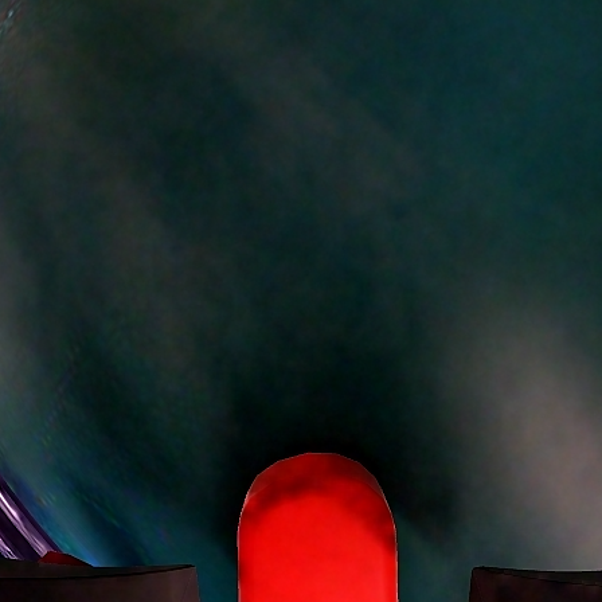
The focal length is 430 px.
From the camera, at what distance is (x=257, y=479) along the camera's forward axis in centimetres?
8.7

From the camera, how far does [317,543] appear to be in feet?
0.245

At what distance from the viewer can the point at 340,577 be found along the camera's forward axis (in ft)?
0.244

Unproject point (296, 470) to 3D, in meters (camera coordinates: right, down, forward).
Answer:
(-0.001, 0.034, 0.081)

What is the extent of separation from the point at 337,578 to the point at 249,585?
0.72 inches

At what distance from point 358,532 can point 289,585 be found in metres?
0.019

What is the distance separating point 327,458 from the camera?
0.284ft

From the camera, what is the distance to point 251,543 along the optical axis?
0.075 metres

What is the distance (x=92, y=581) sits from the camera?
1.85 inches

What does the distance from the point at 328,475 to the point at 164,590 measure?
4.0 centimetres

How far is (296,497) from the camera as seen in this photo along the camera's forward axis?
75 mm

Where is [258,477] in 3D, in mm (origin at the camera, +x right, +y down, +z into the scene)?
(-10, 38, 88)

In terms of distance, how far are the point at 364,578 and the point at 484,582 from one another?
2.5cm

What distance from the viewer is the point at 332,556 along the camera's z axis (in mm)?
74

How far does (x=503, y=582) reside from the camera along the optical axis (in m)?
0.060

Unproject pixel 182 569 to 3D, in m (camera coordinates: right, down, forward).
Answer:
(-0.026, 0.055, 0.076)

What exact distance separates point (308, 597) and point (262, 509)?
0.075 feet
